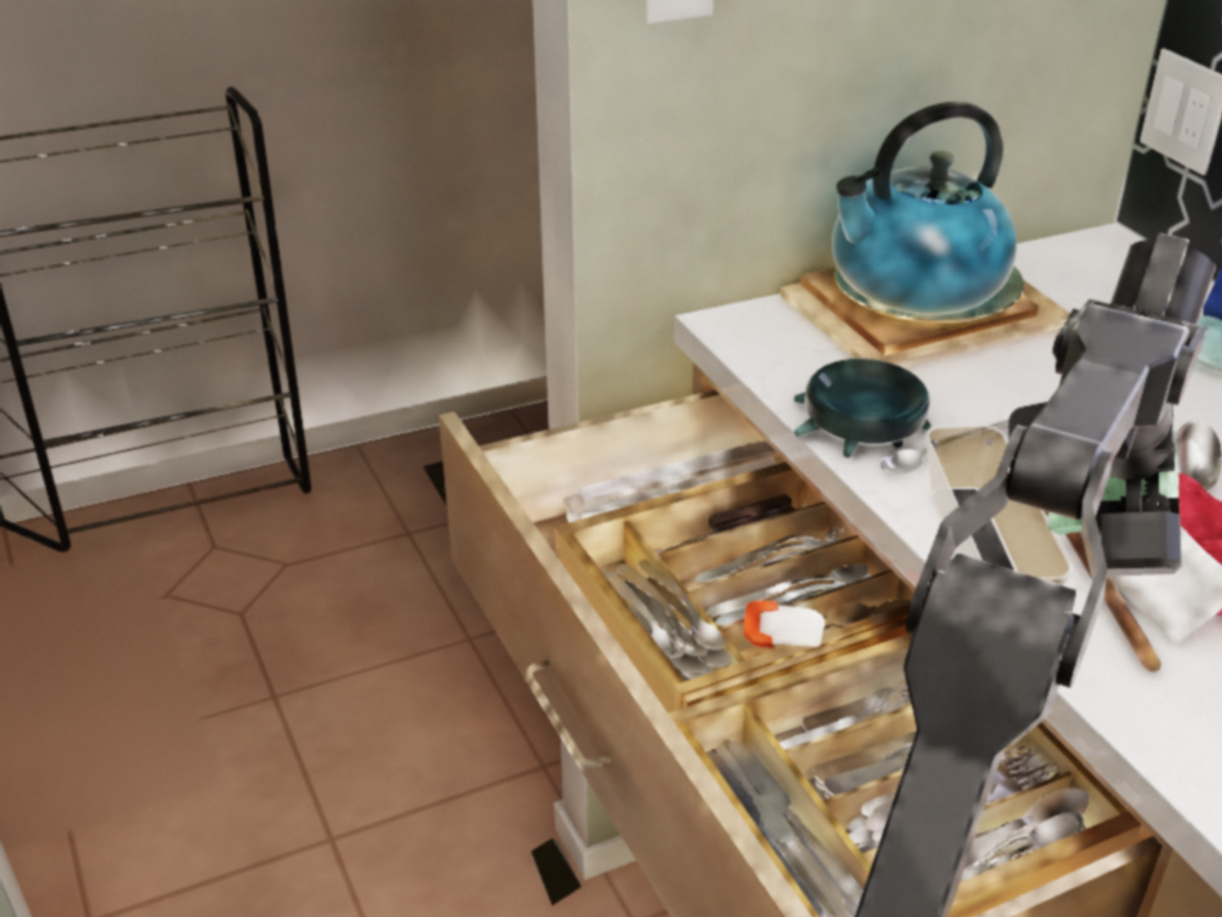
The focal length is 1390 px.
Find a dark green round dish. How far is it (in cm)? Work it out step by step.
Location: (869, 406)
Opposite edges: (806, 408), (929, 408)
Span in pixels = 929 - 806 = 123 px
Real span ≈ 12.2 cm
Depth = focal length × real span / span in pixels = 1390 × 12.2 / 123 = 137.9 cm
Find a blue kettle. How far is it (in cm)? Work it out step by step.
Location: (905, 237)
Opposite edges: (907, 116), (933, 314)
Span in pixels = √((933 - 907)² + (314 - 116)²) = 200 px
Real span ≈ 20.8 cm
Depth = focal length × real span / span in pixels = 1390 × 20.8 / 200 = 144.6 cm
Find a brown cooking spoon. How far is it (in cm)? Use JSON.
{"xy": [1119, 609], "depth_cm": 118.5}
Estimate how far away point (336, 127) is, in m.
2.578
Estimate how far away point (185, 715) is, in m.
2.313
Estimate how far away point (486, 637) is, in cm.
250.3
